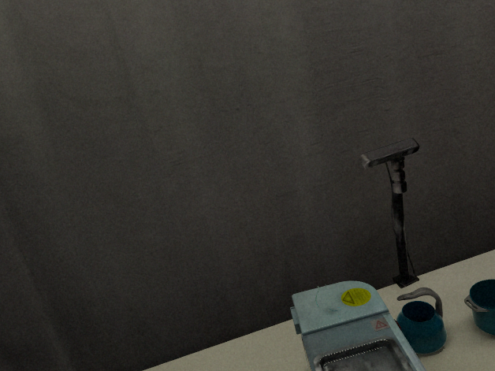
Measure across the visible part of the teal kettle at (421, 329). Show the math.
Actual span ≈ 14.2 cm
Edges: (415, 290), (426, 353)
Apparent span = sqrt((426 - 415)^2 + (353 - 290)^2) = 64 px
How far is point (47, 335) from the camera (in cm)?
127.6
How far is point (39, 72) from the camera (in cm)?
107.6
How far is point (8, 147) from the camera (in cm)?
111.2
